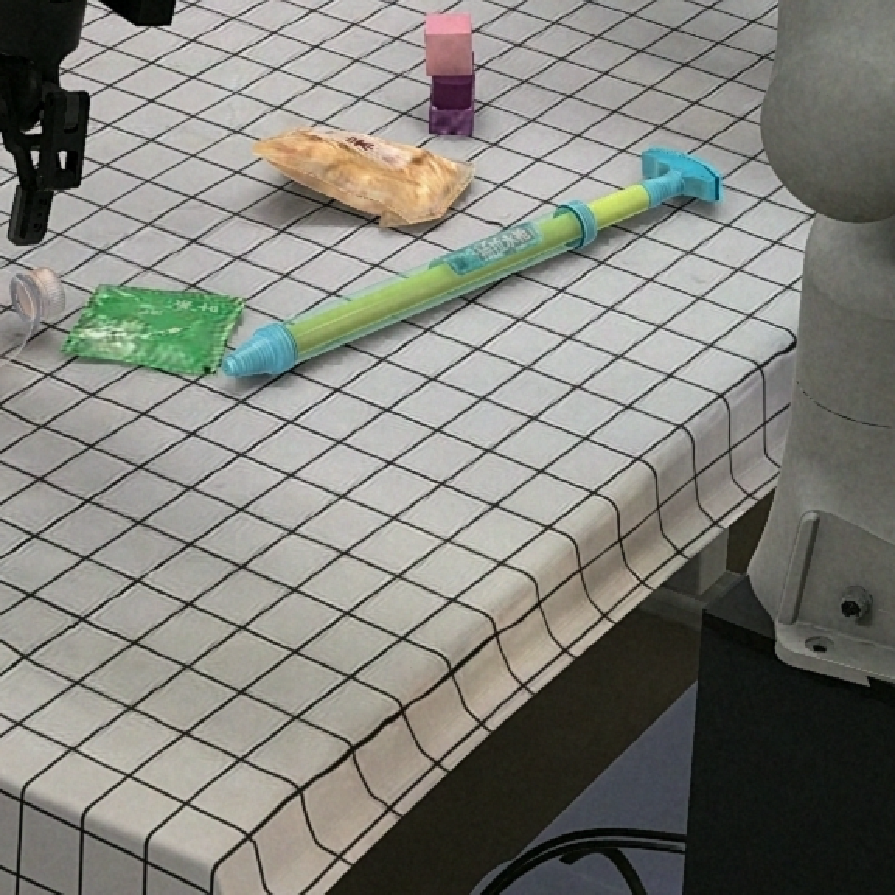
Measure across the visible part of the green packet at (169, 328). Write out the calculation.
Real size: about 9.5 cm
Opposite edges: (81, 318), (228, 336)
Size in the image = sqrt((228 - 81)^2 + (336 - 318)^2) = 148 px
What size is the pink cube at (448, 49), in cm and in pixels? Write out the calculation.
Real size: about 4.4 cm
Opposite edges: (448, 14), (448, 76)
Size in the image = 76 - 14 = 62 px
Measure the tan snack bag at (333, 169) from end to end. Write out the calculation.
Real size: about 13.8 cm
Opposite edges: (253, 146), (451, 203)
Size in the image = sqrt((451 - 253)^2 + (203 - 146)^2) = 206 px
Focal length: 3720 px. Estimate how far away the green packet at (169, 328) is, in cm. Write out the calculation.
Distance from the camera = focal length * real size / size in the image = 3720 * 9.5 / 148 = 238.8 cm
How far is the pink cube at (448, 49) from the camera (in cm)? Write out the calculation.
Distance from the camera = focal length * real size / size in the image = 3720 * 4.4 / 62 = 264.0 cm
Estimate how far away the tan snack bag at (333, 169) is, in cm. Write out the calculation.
Distance from the camera = focal length * real size / size in the image = 3720 * 13.8 / 206 = 249.2 cm
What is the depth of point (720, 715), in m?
2.132
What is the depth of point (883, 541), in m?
2.018
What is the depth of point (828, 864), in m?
2.133
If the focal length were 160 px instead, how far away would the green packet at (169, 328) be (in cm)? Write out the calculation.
Distance from the camera = focal length * real size / size in the image = 160 * 9.5 / 148 = 10.3 cm
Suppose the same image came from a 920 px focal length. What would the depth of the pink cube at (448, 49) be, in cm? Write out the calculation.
Distance from the camera = focal length * real size / size in the image = 920 * 4.4 / 62 = 65.3 cm
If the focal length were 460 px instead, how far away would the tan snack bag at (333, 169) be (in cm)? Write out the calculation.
Distance from the camera = focal length * real size / size in the image = 460 * 13.8 / 206 = 30.8 cm
